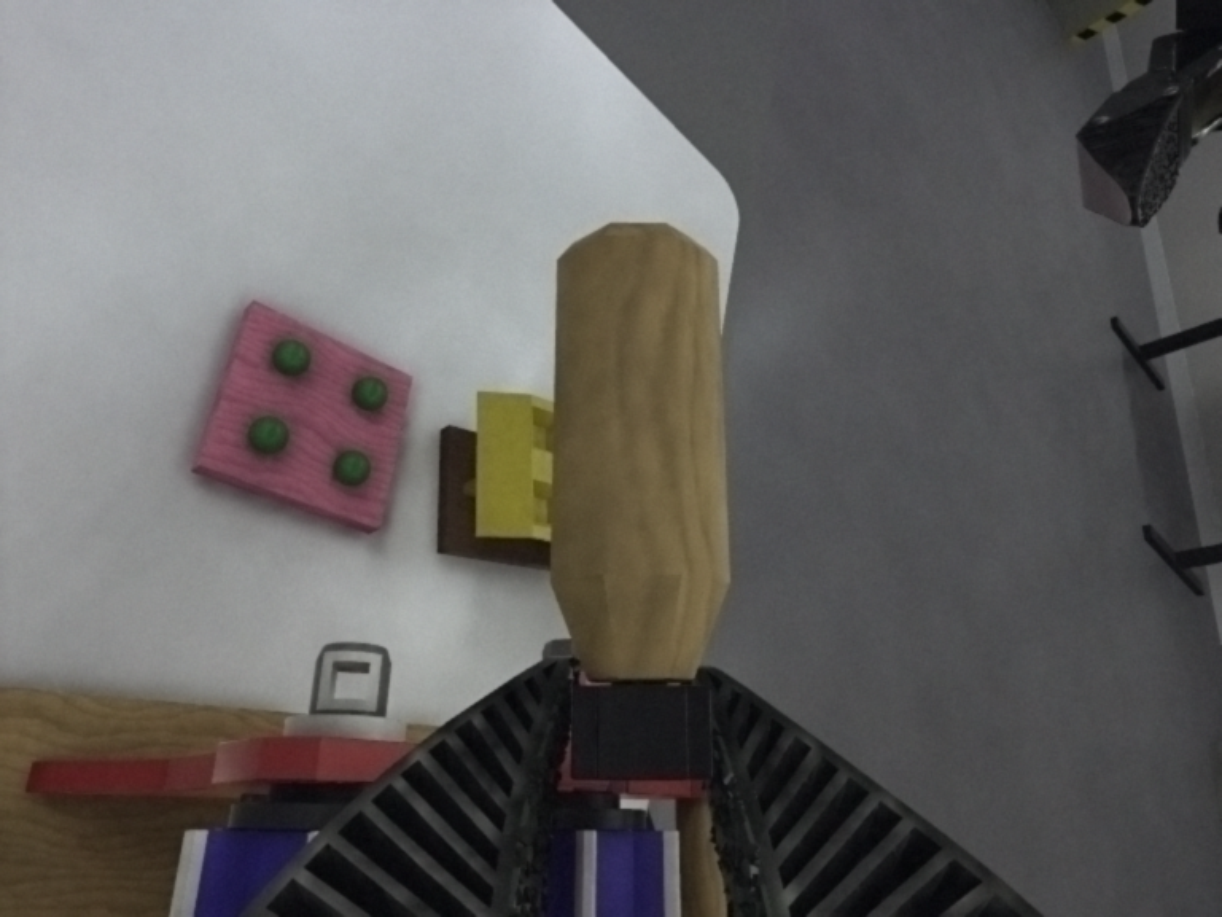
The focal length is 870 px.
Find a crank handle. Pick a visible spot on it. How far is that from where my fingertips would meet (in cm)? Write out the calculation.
Where the fingertips would meet: pixel (632, 653), depth ~ 10.9 cm
Crank handle: pixel (665, 427), depth ~ 9.0 cm
Ahead = object depth - fingertip depth = 9.0 - 10.9 = -1.9 cm
Right of the fingertips ~ 0.3 cm
Down from the fingertips ~ -2.8 cm
Straight-line distance = sqrt(ahead**2 + right**2 + down**2) = sqrt((-1.9)**2 + 0.3**2 + (-2.8)**2) = 3.4 cm
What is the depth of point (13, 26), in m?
0.382
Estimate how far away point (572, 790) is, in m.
0.255
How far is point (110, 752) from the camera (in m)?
0.317
